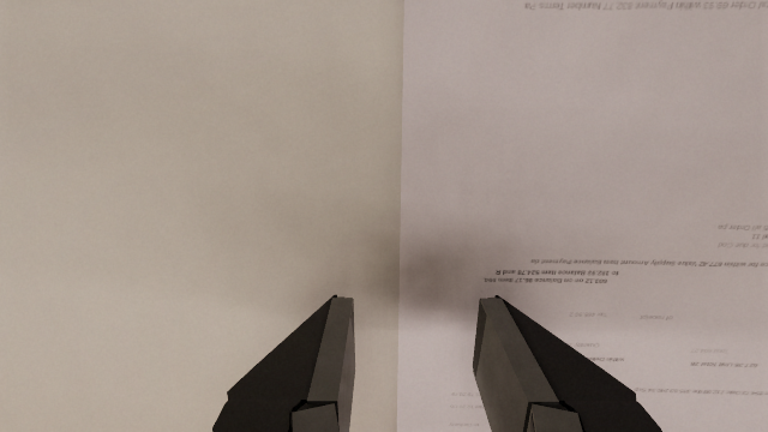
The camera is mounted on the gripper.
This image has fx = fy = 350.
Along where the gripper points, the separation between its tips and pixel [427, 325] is 1.5 centimetres.
